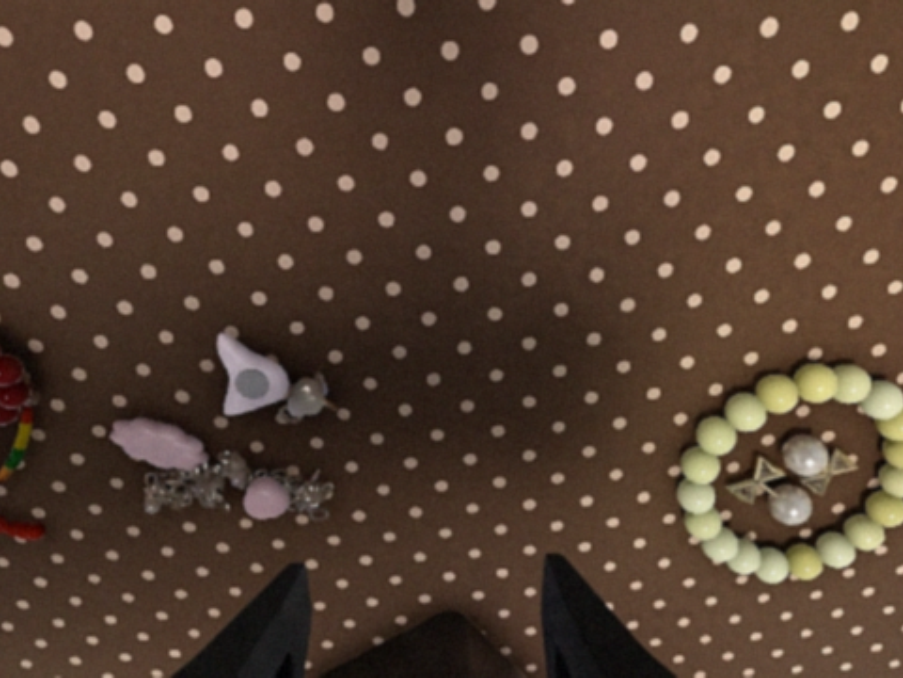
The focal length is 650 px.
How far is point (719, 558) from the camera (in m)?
0.19
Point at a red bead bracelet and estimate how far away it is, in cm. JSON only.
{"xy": [2, 415], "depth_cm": 16.2}
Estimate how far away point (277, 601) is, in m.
0.10
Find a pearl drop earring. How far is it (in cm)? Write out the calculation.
Location: (791, 498)
Edges: (752, 476), (799, 523)
Size in the image = √((799 − 752)² + (523 − 476)²) = 66 px
True size ≈ 1.8 cm
Depth = focal length × true size / size in the image = 650 × 1.8 / 66 = 17.7 cm
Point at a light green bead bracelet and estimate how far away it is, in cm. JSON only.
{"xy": [887, 420], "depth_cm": 17.3}
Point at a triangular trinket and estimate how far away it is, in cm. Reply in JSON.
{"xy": [266, 379], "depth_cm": 16.5}
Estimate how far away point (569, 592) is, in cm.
9.9
